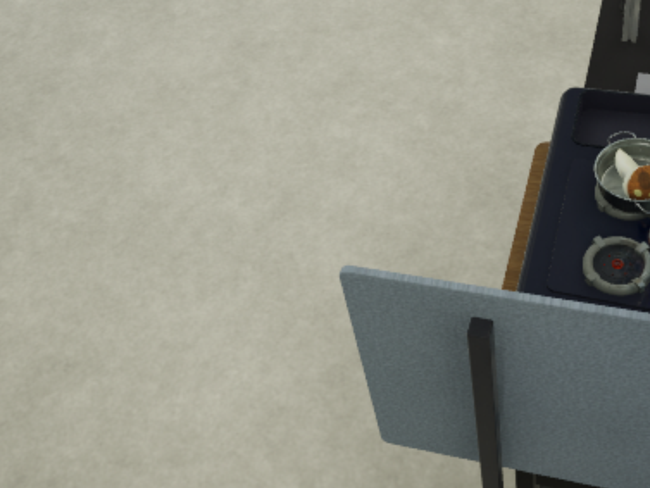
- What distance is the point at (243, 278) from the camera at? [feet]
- 7.1 ft.
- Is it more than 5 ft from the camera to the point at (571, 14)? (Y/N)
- Y.
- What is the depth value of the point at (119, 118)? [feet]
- 8.3 ft.
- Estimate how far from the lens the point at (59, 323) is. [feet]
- 7.1 ft.
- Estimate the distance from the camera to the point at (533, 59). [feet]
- 7.9 ft.
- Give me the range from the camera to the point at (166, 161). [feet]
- 7.9 ft.
